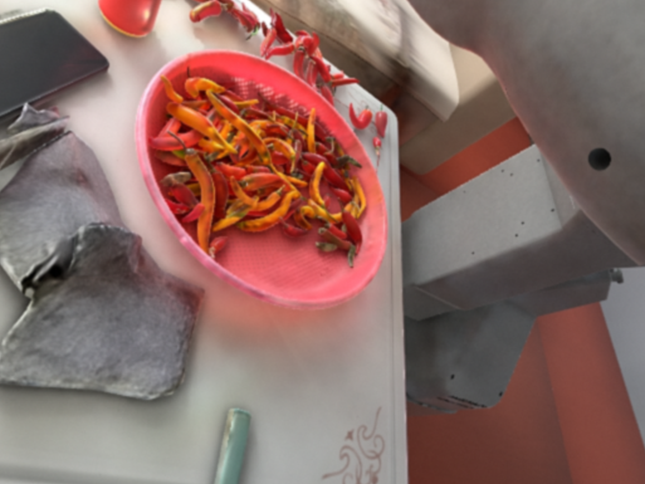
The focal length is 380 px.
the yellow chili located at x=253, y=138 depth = 47.5 centimetres
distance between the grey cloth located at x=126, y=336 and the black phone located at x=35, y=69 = 28.0 centimetres
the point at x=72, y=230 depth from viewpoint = 32.3 centimetres
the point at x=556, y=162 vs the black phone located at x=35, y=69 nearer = The point at x=556, y=162
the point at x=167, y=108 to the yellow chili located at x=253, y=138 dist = 10.2 centimetres
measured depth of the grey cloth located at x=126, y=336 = 32.9 centimetres
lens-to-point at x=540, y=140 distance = 21.3 centimetres
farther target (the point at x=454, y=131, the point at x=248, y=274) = The point at x=454, y=131
